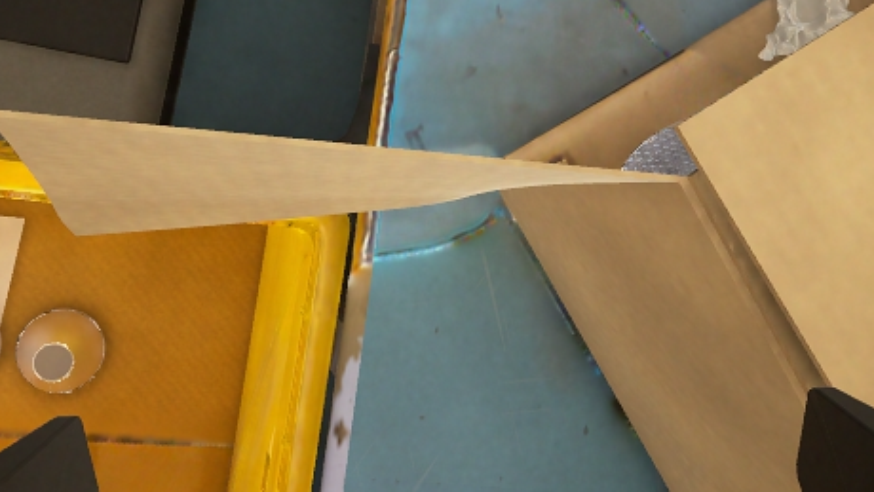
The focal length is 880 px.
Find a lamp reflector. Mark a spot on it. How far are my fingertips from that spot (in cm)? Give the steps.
Where the fingertips would meet: pixel (444, 440), depth ≈ 11.1 cm
Lamp reflector: pixel (92, 344), depth ≈ 73.6 cm
Ahead = object depth − fingertip depth = 73.6 − 11.1 = 62.5 cm
Right of the fingertips ≈ -28.0 cm
Down from the fingertips ≈ 14.2 cm
Total distance = √(ahead² + right² + down²) = √(62.5² + (-28.0)² + 14.2²) = 69.9 cm
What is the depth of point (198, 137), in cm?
23.9
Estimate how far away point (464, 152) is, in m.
0.427
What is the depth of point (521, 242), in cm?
42.9
